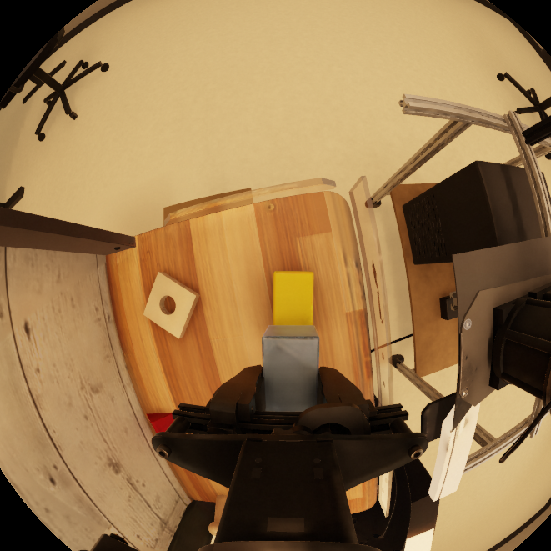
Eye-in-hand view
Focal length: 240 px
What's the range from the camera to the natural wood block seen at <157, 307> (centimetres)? 19.4 cm
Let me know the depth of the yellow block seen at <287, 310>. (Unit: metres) 0.167 m
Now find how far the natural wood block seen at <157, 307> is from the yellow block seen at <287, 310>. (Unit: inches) 4.6 in
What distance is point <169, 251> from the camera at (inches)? 8.0 in
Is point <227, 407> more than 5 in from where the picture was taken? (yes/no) No
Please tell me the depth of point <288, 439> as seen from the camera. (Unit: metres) 0.062 m
